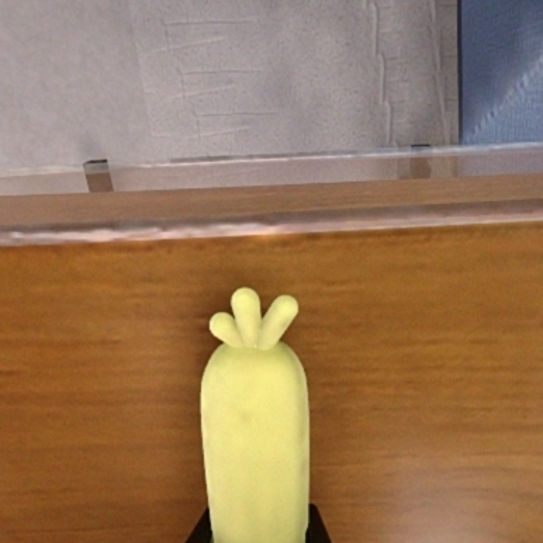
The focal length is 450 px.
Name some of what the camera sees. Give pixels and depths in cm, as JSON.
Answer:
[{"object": "spoon", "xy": [246, 521], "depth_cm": 8.4}]

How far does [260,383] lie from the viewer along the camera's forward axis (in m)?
0.08

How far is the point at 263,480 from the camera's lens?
8.0cm

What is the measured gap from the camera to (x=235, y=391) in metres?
0.08

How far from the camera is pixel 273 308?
0.249 feet

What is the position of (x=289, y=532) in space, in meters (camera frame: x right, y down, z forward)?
(0.004, 0.052, 0.087)

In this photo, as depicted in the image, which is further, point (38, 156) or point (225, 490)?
point (38, 156)

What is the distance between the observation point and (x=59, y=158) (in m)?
0.78

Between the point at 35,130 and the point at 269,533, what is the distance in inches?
32.31

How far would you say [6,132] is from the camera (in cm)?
76.6

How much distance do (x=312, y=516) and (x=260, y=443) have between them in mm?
34

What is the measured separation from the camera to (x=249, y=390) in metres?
0.08

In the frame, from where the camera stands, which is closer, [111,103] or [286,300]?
[286,300]

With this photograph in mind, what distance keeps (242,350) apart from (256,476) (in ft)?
0.08

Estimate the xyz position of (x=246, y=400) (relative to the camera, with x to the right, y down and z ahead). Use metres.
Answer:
(-0.004, 0.022, 0.076)

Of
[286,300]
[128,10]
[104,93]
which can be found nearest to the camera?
[286,300]

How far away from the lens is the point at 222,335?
77 millimetres

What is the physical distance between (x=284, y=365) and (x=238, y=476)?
0.073 feet
